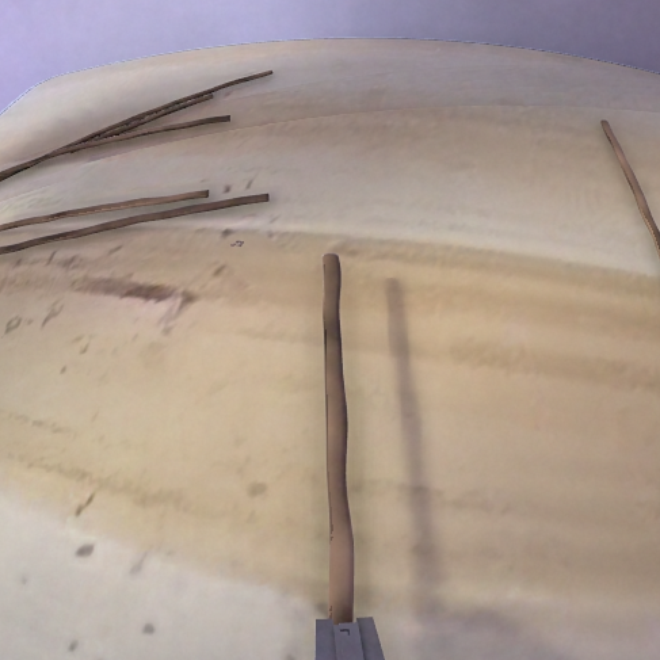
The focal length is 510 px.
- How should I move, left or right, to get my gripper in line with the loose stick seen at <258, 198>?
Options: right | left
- left
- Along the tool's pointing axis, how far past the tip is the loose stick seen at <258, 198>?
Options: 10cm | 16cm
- 16cm
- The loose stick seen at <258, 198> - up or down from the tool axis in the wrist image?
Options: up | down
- up
